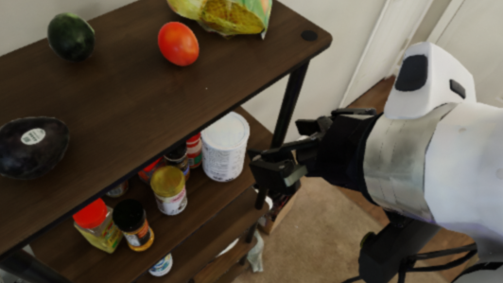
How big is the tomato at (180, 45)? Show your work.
Real size ≈ 6.5 cm
Edge pixels: (162, 27), (195, 60)
Size in pixels = √((195 - 162)² + (60 - 27)²) = 47 px
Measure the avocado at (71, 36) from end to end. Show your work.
Real size ≈ 6.1 cm
Edge pixels: (55, 53), (86, 22)
Size in pixels = √((86 - 55)² + (53 - 22)²) = 44 px
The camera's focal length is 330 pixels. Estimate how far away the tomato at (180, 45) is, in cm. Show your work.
Depth = focal length × real size / size in pixels = 330 × 6.5 / 47 = 45.6 cm
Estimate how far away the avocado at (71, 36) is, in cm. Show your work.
Depth = focal length × real size / size in pixels = 330 × 6.1 / 44 = 45.7 cm
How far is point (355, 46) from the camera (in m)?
1.742
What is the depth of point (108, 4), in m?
0.679
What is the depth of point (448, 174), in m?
0.194
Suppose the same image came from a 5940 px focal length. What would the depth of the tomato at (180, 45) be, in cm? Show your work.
Depth = focal length × real size / size in pixels = 5940 × 6.5 / 47 = 821.5 cm
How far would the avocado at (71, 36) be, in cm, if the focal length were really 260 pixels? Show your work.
Depth = focal length × real size / size in pixels = 260 × 6.1 / 44 = 36.0 cm
